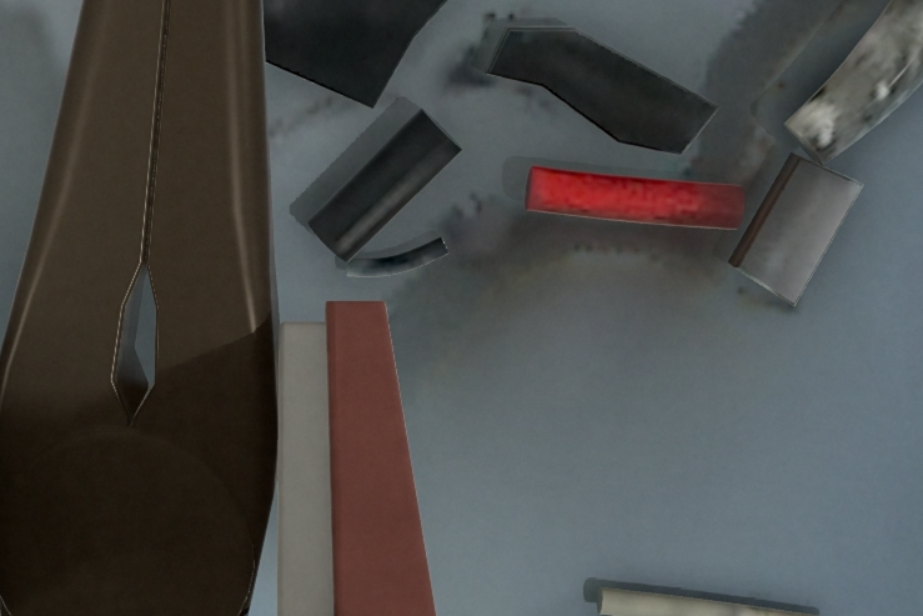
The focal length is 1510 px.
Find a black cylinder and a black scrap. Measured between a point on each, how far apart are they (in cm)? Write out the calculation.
Black cylinder: at (425, 150), depth ~ 14.5 cm
Black scrap: at (580, 83), depth ~ 14.6 cm
Difference across the image ~ 1.6 cm
Depth difference = 14.6 - 14.5 = 0.1 cm
Straight-line distance = sqrt(difference across the image**2 + depth difference**2) = sqrt(1.6**2 + 0.1**2) = 1.6 cm
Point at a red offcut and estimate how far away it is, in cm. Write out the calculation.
Location: (700, 196)
Edge pixels: (525, 188), (744, 209)
Span in the image = sqrt((744 - 525)**2 + (209 - 188)**2) = 220 px
Real span ~ 2.1 cm
Distance from the camera = focal length * real span / span in the image = 1510 * 2.1 / 220 = 14.4 cm
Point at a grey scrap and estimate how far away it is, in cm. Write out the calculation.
Location: (782, 238)
Edge pixels: (760, 284), (827, 167)
Span in the image = sqrt((827 - 760)**2 + (284 - 167)**2) = 135 px
Real span ~ 1.3 cm
Distance from the camera = focal length * real span / span in the image = 1510 * 1.3 / 135 = 14.5 cm
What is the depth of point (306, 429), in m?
0.089
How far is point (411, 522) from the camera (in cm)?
8.3
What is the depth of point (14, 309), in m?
0.098
